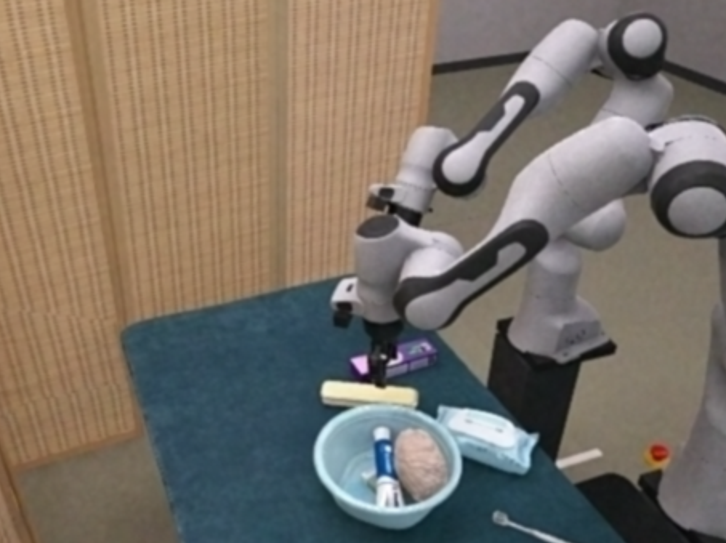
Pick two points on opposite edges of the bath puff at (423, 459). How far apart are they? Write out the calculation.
Actual size ≈ 8.8 cm
Opposite edges: (397, 476), (440, 450)
Size in the image = sqrt((440 - 397)^2 + (476 - 450)^2) = 50 px
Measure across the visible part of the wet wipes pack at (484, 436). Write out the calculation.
Actual size ≈ 9.3 cm
Opposite edges: (477, 459), (491, 415)
Size in the image = sqrt((491 - 477)^2 + (459 - 415)^2) = 46 px
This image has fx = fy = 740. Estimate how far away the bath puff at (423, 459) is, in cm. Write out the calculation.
Depth = focal length * actual size / size in the image = 740 * 8.8 / 50 = 130.2 cm
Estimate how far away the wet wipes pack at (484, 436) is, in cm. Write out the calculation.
Depth = focal length * actual size / size in the image = 740 * 9.3 / 46 = 149.6 cm
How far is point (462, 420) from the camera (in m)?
1.416
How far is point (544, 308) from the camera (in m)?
1.583
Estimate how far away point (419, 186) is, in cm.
151.6
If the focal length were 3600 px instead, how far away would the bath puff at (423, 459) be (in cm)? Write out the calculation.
Depth = focal length * actual size / size in the image = 3600 * 8.8 / 50 = 633.6 cm
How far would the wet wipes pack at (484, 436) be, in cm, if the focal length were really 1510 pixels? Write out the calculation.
Depth = focal length * actual size / size in the image = 1510 * 9.3 / 46 = 305.3 cm
